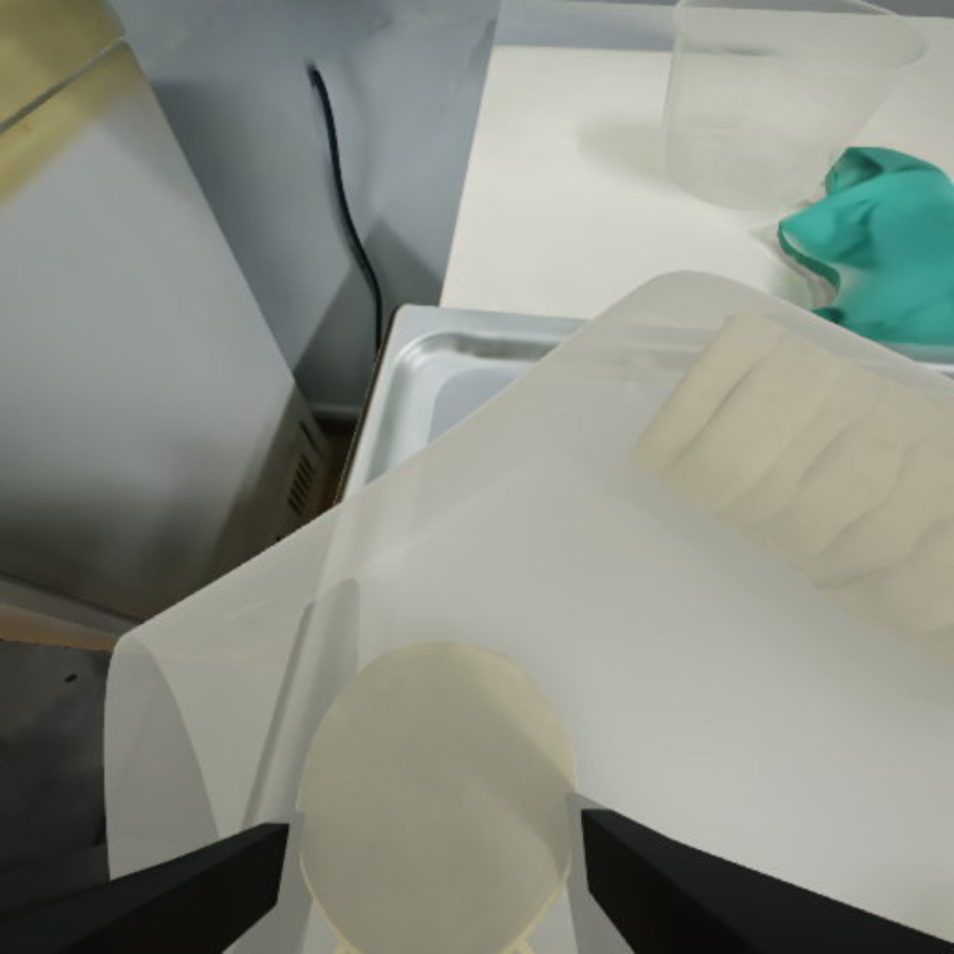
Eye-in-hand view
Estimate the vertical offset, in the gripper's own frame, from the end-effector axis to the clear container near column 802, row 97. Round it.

Up by 24 cm.

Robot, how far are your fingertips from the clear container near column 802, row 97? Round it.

Approx. 30 cm.

